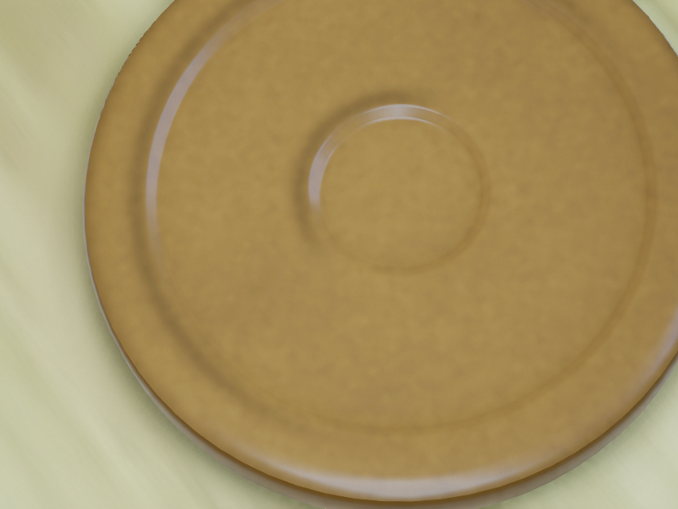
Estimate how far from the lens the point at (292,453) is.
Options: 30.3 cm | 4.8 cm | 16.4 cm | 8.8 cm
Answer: 30.3 cm
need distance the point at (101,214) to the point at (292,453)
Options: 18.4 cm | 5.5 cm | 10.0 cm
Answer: 5.5 cm
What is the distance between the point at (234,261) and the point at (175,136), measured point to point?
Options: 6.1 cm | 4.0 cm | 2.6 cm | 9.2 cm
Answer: 2.6 cm
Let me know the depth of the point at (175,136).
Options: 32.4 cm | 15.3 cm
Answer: 32.4 cm
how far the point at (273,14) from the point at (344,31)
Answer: 1.3 cm
